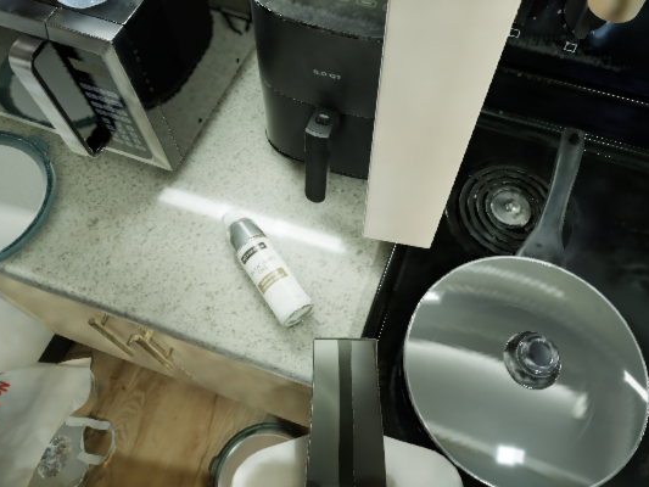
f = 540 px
Operator: Could you check which is nearer to the camera, the white plastic bag seen at (9, 435) or the open cabinet door seen at (429, 96)? Tell me briefly.
Robot: The closer one is the open cabinet door.
Operator: the glass pan lid seen at (575, 416) or the point at (185, 437) nearer to camera
Tell me briefly.
Robot: Should be the glass pan lid seen at (575, 416).
Operator: Camera-to-point at (200, 44) range? A rough figure will do. Tell me briefly.
Robot: Estimated at 80cm.
Operator: The point at (63, 194) or the point at (121, 409): which one is farther away from the camera? Tell me briefly.
Robot: The point at (121, 409), by depth.
